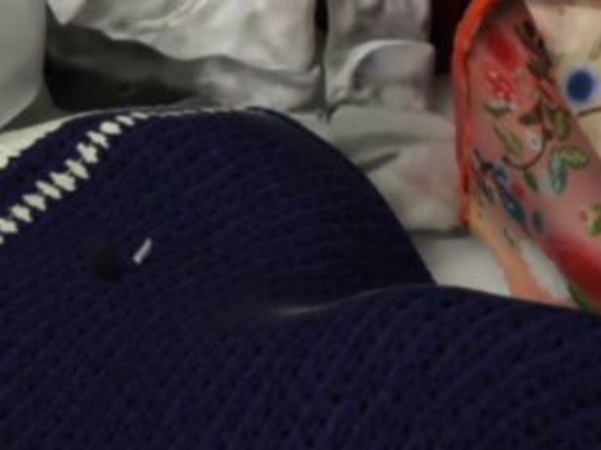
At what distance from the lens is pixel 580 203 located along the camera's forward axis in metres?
0.539

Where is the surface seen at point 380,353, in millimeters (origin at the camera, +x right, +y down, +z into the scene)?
(27, 44, 482)

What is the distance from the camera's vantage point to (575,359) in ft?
1.535

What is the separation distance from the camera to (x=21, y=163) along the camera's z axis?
625mm

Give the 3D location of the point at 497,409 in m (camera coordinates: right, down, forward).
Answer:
(0.066, 0.062, 0.473)

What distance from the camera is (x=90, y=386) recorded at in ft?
1.782

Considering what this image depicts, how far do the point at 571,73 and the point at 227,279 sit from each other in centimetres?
15.9

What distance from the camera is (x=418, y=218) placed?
644 mm

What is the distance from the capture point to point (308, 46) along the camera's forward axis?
67.7 centimetres

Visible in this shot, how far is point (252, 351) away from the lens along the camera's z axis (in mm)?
501

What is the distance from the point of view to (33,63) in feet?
2.190

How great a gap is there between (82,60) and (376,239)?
19.0 cm

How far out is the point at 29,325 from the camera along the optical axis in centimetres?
57.1

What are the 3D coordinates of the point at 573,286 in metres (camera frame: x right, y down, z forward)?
(0.110, 0.025, 0.566)
